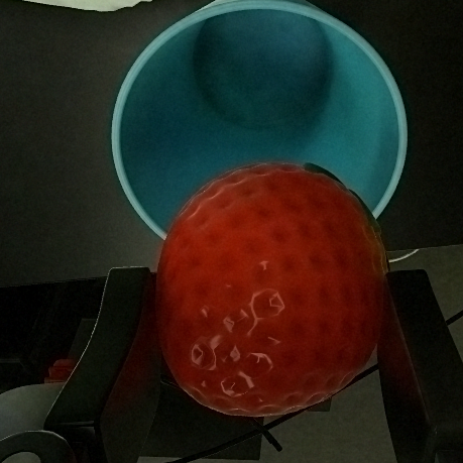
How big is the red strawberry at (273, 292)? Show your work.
True size ≈ 4.5 cm
Edge pixels: (273, 162), (273, 415)
Size in the image = 415 − 162 = 253 px
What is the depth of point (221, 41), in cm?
22.4
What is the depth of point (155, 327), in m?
0.112
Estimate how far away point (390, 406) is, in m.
0.103
